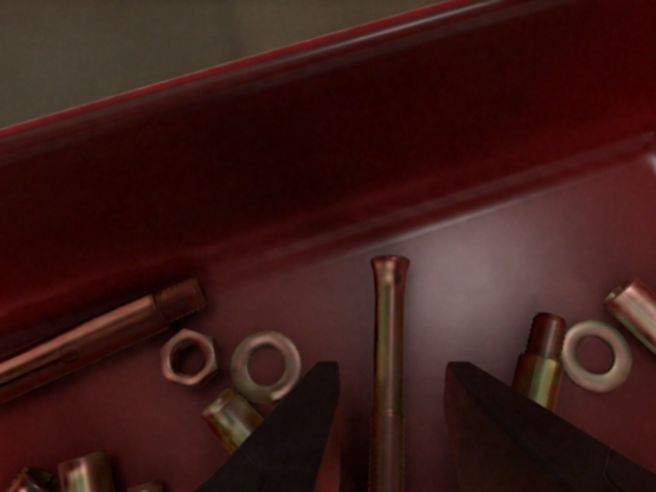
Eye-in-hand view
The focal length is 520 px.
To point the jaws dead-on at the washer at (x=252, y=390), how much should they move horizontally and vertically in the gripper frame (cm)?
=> The horizontal and vertical correction to target the washer at (x=252, y=390) is 2.9 cm to the left and 1.0 cm down.
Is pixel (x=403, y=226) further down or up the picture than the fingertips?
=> In the picture, pixel (x=403, y=226) appears further up.
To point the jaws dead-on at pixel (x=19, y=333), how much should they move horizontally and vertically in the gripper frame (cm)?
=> The horizontal and vertical correction to target pixel (x=19, y=333) is 8.2 cm to the left and 0.1 cm up.
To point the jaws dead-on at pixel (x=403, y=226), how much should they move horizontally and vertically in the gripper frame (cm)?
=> The horizontal and vertical correction to target pixel (x=403, y=226) is 0.6 cm to the right and 2.2 cm up.
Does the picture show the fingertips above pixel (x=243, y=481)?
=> Yes.
